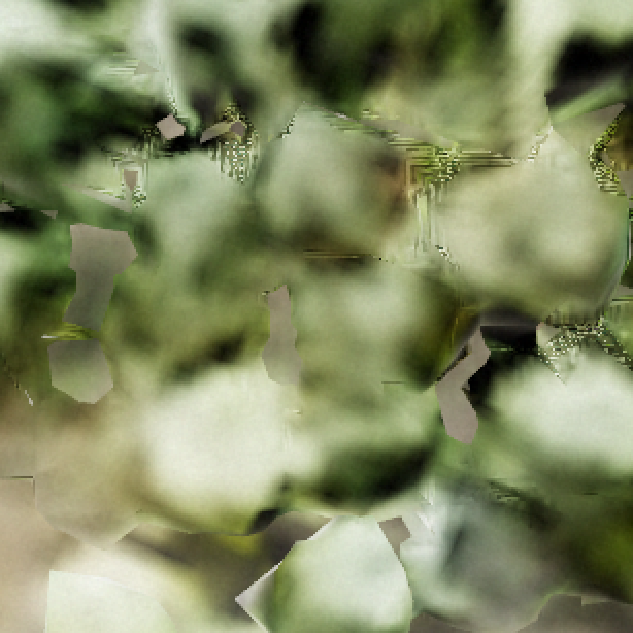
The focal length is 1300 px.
| the spot at (475, 355) camera distance | 0.11m |
| the spot at (75, 110) depth estimate | 0.09m |
| 3D distance between the spot at (198, 186) and the spot at (475, 355) | 0.03m |
| the spot at (159, 454) distance from viewpoint | 0.10m |
